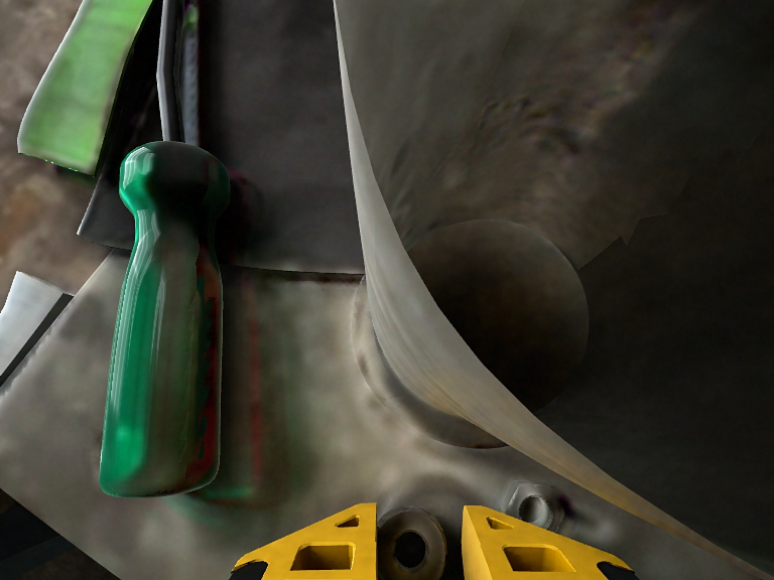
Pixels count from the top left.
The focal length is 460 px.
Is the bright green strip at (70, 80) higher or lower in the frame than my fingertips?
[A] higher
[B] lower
A
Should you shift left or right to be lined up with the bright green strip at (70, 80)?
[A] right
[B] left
B
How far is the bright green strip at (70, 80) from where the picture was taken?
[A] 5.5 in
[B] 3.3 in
A
